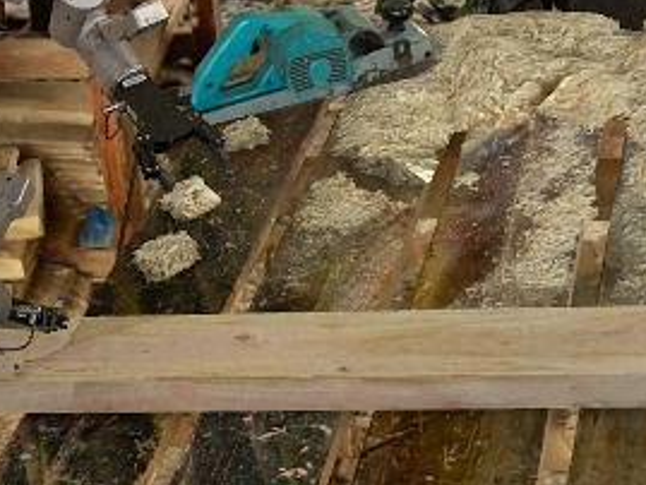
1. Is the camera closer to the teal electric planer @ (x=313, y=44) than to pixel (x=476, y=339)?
no
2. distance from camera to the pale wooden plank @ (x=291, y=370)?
6.4 ft
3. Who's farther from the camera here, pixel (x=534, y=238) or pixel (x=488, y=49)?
pixel (x=488, y=49)
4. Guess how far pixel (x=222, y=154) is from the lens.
6.7 ft
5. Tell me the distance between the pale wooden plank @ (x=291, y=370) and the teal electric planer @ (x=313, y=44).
2.4 ft
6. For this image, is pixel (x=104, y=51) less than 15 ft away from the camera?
yes
